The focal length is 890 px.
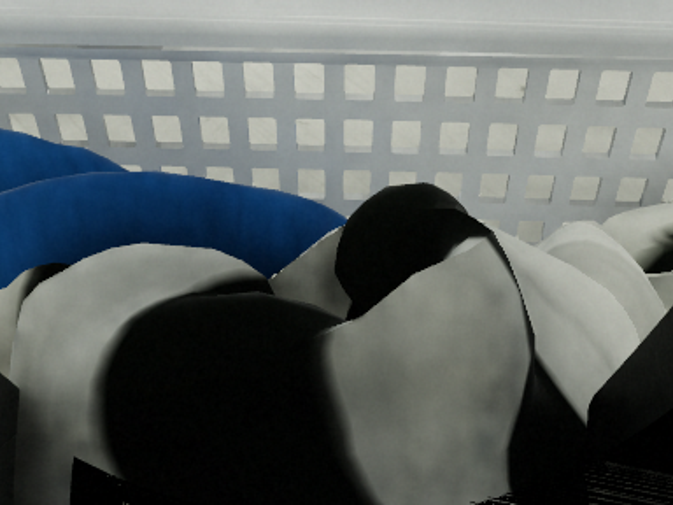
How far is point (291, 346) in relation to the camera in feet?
0.295

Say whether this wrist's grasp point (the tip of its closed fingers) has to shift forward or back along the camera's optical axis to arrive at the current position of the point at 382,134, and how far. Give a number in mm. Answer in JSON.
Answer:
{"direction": "forward", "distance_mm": 93}

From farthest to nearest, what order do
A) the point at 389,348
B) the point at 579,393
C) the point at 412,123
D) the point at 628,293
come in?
the point at 412,123, the point at 628,293, the point at 579,393, the point at 389,348

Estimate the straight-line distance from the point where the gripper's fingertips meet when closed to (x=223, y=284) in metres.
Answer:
0.016

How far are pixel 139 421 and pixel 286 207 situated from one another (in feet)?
0.196

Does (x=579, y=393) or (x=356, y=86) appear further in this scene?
(x=356, y=86)

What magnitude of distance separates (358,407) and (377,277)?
31 millimetres

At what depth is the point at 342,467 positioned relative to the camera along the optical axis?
9.1cm

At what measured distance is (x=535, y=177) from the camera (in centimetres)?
28.7

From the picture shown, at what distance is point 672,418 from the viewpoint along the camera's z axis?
0.055 ft

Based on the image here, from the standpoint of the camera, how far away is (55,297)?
0.338 feet

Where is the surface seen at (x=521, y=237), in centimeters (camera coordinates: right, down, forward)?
(5.7, -0.5, 27.6)

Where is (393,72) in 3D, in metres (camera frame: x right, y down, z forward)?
(0.012, -0.037, 0.185)

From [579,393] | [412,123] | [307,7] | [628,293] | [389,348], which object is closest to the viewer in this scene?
[389,348]

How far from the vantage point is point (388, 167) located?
0.202 meters

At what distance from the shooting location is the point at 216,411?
0.089 meters

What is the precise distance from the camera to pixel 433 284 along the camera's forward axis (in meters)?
0.092

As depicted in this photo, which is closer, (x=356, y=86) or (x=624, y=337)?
(x=624, y=337)

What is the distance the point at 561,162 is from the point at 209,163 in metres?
0.079

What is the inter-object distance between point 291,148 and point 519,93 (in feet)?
0.434

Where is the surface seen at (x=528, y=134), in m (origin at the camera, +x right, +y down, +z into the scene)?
(0.042, -0.026, 0.194)

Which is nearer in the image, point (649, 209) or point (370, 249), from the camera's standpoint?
point (370, 249)

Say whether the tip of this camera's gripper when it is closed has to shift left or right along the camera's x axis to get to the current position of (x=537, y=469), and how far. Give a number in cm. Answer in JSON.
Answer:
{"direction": "right", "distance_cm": 2.6}

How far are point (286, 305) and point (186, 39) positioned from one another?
102 mm

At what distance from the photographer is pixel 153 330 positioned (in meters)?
0.093

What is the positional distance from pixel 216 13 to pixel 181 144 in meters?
0.034

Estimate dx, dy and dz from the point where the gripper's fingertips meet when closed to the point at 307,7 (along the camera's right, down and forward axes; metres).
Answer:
(-0.003, -0.064, 0.077)
